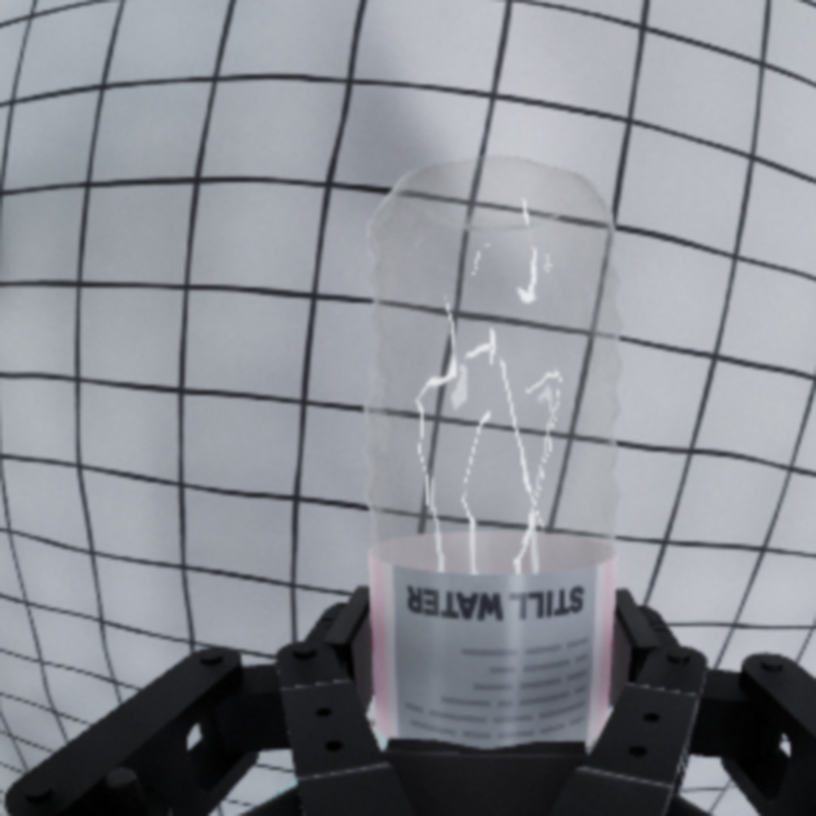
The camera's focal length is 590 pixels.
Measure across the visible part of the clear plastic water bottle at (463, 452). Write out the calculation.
Physical size ~ 5.4 cm
Edge pixels: (364, 451), (618, 456)
Size in the image = sqrt((618 - 364)**2 + (456 - 451)**2) = 254 px
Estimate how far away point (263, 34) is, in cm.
15.4
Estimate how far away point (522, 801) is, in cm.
7.1
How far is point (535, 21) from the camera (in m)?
0.16
